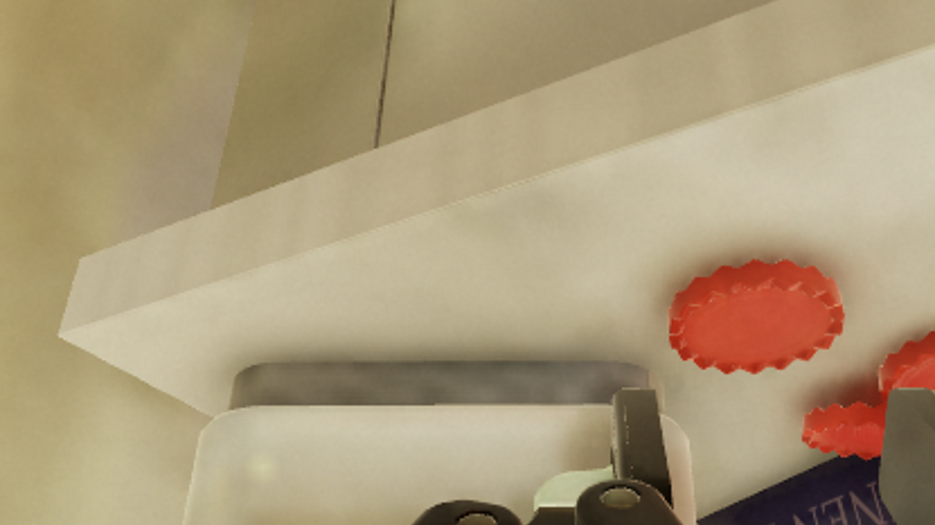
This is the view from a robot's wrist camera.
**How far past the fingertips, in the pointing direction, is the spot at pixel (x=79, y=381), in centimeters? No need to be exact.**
6 cm

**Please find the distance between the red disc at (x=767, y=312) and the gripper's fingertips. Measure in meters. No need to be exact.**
0.02 m

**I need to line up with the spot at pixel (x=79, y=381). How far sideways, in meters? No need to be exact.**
0.16 m left

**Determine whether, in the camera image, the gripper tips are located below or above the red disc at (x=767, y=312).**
below

